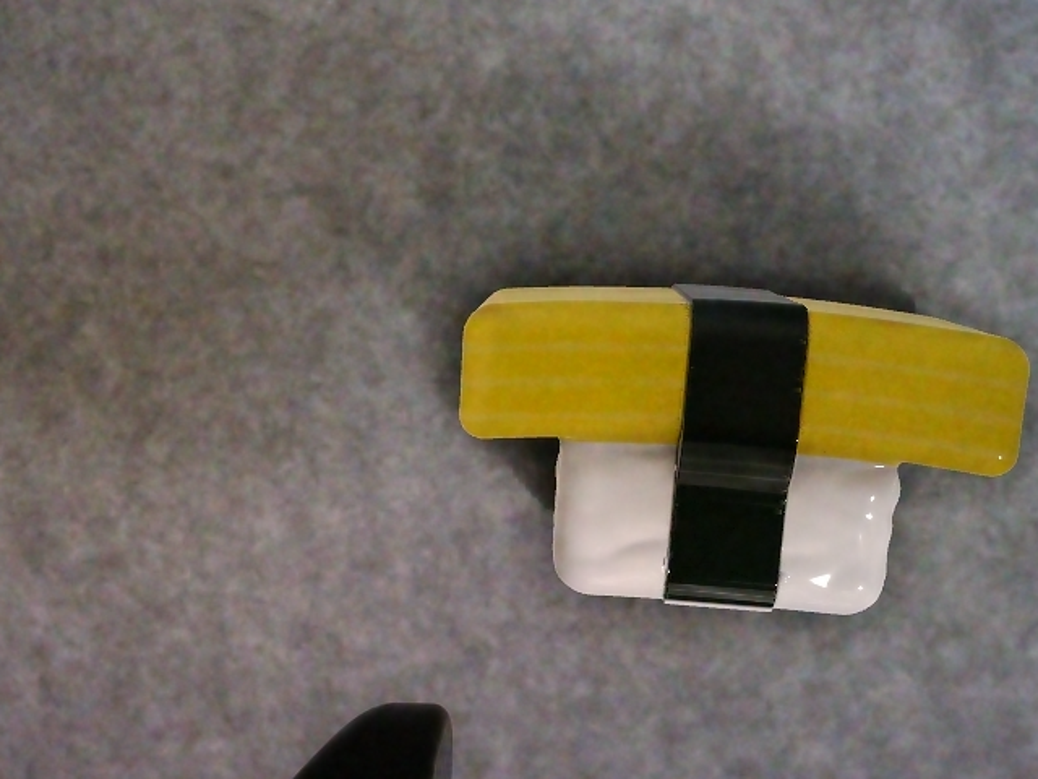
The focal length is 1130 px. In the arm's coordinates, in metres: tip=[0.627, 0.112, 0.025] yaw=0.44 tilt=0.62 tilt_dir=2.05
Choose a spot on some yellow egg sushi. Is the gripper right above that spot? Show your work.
Yellow egg sushi: pixel (735, 448)
Spot straight below the gripper: (688, 613)
Error right in the image ≈ 0.002 m
Error up in the image ≈ 0.016 m
Image right, in the arm's axes = (cos(yaw), sin(yaw)) = (cos(0.44), sin(0.44)) = (0.905, 0.426)
Image up, in the arm's axes = (-sin(yaw), cos(yaw)) = (-0.426, 0.905)
Move = error right × image right + error up × image up = 0.002 × (0.905, 0.426) + 0.016 × (-0.426, 0.905) = (-0.005, 0.015) m
Goal = tip + move = (0.627, 0.112) + (-0.005, 0.015) = (0.622, 0.127) m
Length of the move = √((-0.005)² + 0.015²) = 0.016 m
Lined up (within 0.02 m)? 0.016 < 0.02, so yes
